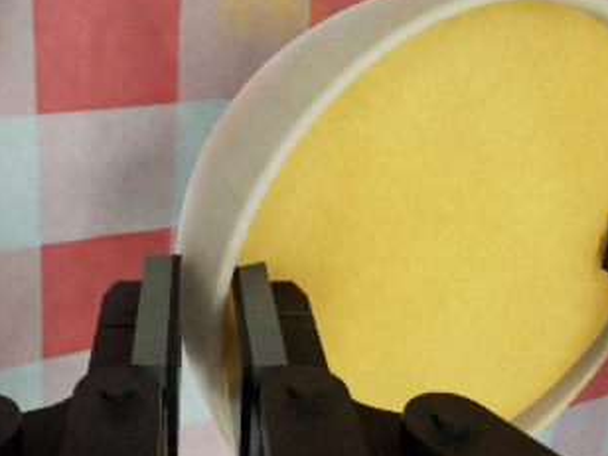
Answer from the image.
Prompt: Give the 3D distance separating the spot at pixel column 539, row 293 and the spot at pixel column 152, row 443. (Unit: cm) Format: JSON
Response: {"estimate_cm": 11.7}

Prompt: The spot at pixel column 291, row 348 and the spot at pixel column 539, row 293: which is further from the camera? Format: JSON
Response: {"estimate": "spot at pixel column 539, row 293"}

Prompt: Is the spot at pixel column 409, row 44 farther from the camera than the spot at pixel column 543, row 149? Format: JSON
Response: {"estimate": false}

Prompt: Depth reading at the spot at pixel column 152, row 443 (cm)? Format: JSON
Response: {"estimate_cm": 10.0}

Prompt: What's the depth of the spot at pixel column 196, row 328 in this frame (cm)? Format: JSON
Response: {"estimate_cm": 14.5}

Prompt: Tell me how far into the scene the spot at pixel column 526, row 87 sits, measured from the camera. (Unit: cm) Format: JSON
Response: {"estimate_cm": 16.5}

